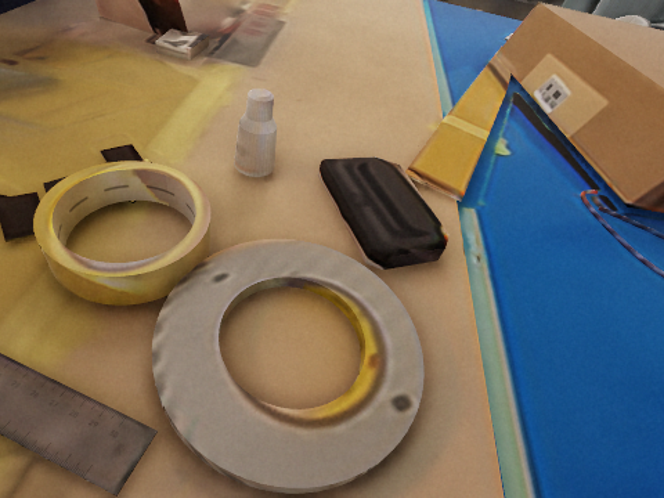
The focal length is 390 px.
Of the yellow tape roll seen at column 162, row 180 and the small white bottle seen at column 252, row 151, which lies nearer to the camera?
the yellow tape roll
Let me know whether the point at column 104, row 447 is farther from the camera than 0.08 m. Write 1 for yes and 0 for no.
1
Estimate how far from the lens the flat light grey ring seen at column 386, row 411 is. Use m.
about 0.184 m
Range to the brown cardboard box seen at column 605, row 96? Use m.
about 0.456 m
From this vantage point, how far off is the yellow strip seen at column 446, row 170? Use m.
about 0.355 m
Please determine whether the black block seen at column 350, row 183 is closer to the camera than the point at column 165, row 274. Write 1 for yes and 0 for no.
0
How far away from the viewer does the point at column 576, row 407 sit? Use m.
about 0.236 m
